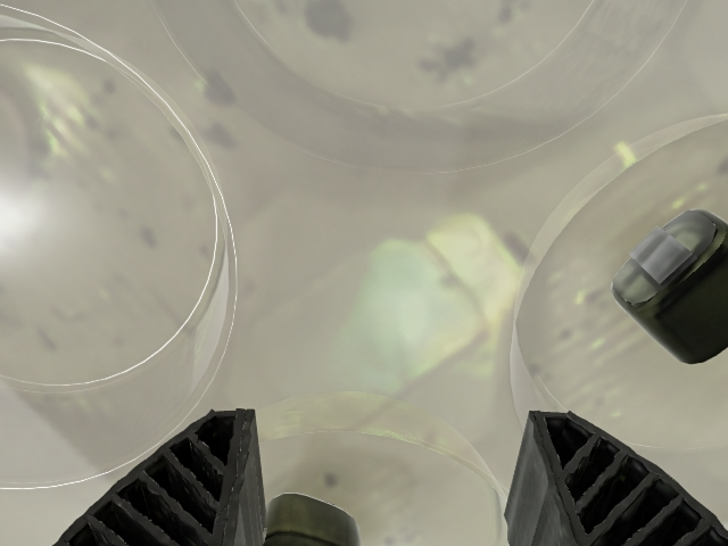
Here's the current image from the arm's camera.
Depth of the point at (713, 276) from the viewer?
about 16.2 cm
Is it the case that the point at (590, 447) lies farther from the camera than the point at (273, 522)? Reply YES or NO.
NO
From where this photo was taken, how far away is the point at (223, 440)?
about 10.6 cm
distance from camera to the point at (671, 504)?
about 9.3 cm
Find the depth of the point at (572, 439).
about 10.5 cm
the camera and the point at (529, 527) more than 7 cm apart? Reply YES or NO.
YES
